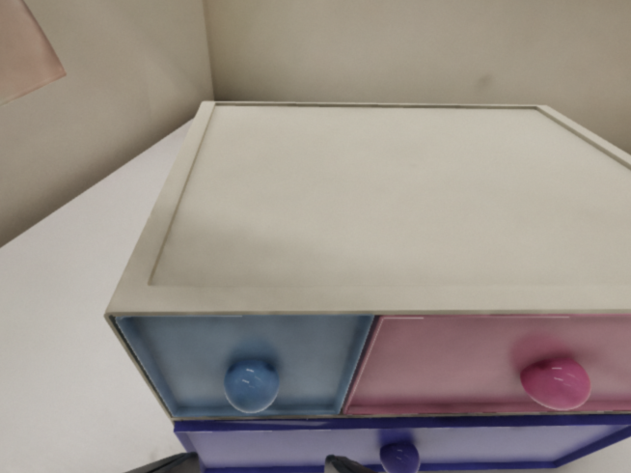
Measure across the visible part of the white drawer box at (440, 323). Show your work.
Actual span ~ 22.8 cm
Edge pixels: (439, 471), (443, 104)
Span in the image = sqrt((443 - 439)**2 + (471 - 104)**2) = 367 px
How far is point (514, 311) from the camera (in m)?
0.09
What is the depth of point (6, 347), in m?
0.26
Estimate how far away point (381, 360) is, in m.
0.12
